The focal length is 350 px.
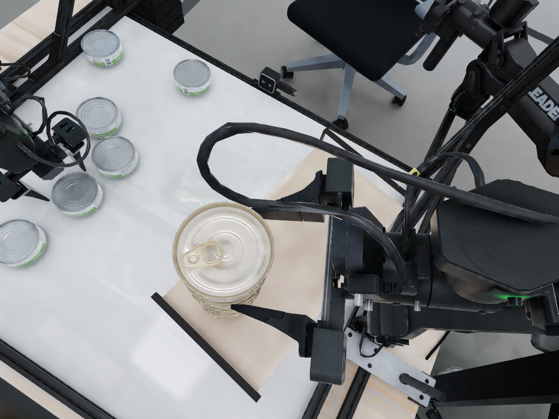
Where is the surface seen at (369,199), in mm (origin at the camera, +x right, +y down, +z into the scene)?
(162, -17, 626)

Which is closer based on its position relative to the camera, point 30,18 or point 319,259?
point 319,259

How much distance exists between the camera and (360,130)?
1.831 meters

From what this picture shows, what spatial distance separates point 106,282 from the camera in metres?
0.655

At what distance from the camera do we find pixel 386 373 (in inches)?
24.92

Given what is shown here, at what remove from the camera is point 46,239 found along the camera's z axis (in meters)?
0.667

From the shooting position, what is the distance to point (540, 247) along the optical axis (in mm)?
171

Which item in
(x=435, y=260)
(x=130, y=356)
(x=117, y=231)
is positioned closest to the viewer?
(x=435, y=260)

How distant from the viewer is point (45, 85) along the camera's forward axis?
0.793m

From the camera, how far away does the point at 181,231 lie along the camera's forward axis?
0.297m

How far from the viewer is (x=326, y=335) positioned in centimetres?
24.8

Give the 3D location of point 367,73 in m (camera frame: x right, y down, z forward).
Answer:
(0.353, -0.548, 1.396)

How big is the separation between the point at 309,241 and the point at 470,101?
1.887ft

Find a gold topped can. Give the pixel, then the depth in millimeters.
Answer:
[228, 242], 302 millimeters

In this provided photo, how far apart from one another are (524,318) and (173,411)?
1.825ft

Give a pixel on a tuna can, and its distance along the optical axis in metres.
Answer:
[109,162], 0.711 metres

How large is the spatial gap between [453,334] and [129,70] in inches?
61.84

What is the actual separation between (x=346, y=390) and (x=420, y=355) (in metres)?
0.162

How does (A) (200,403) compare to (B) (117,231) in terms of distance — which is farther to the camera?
(B) (117,231)
